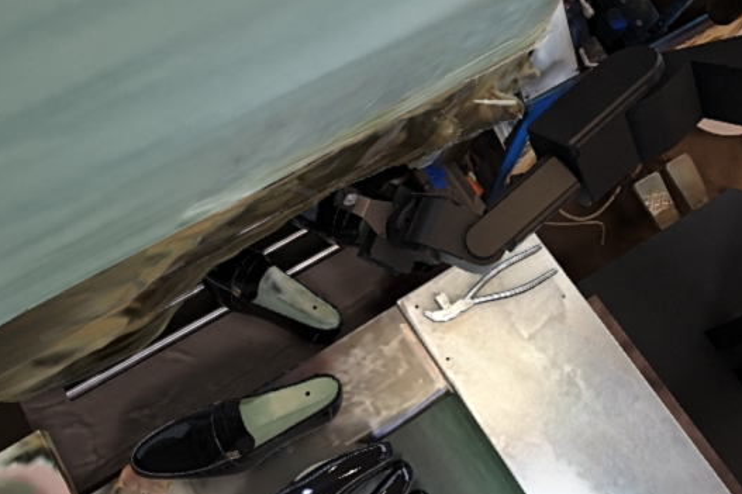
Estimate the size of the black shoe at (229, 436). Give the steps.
Actual span ≈ 26.4 cm
Endpoints: (132, 469), (343, 399)
Span in the image = √((343 − 132)² + (469 − 399)²) = 222 px
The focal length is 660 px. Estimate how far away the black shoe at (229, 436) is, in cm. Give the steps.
Depth = focal length × actual span / span in the image = 660 × 26.4 / 222 = 78.5 cm
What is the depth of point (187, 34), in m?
0.398
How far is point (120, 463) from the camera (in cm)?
90.2
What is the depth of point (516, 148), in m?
1.272
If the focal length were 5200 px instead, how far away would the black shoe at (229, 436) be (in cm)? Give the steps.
Depth = focal length × actual span / span in the image = 5200 × 26.4 / 222 = 618.4 cm
